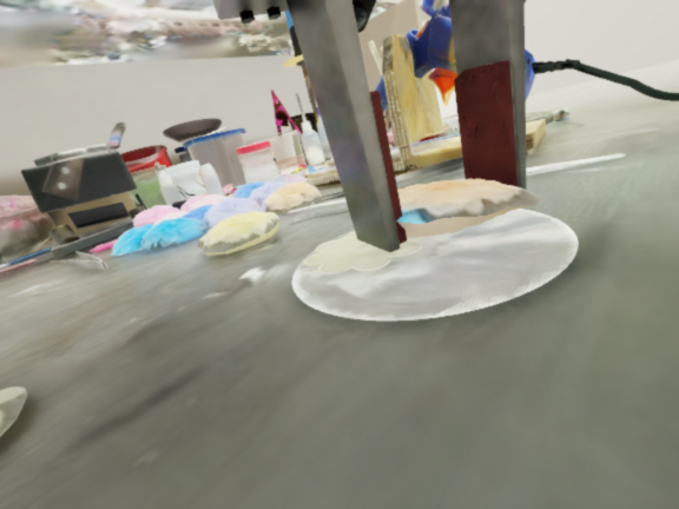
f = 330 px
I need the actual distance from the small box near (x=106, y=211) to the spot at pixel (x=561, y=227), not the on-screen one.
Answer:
That's roughly 42.1cm.
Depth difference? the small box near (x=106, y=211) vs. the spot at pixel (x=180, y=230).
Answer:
by 10.5cm
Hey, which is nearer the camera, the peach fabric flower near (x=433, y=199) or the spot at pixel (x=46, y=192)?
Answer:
The peach fabric flower near (x=433, y=199) sits closer.
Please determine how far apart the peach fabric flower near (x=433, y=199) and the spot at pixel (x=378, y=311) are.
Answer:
That's roughly 3.7cm.
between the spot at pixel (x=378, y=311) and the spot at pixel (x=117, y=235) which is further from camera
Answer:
The spot at pixel (x=117, y=235).
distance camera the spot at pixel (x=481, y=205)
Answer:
Somewhere near 9.1cm.
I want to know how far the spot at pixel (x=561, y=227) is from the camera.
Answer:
Estimated at 10.7cm.
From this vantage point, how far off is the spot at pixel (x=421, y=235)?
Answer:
The camera is 9.5cm from the spot at pixel (x=421, y=235).
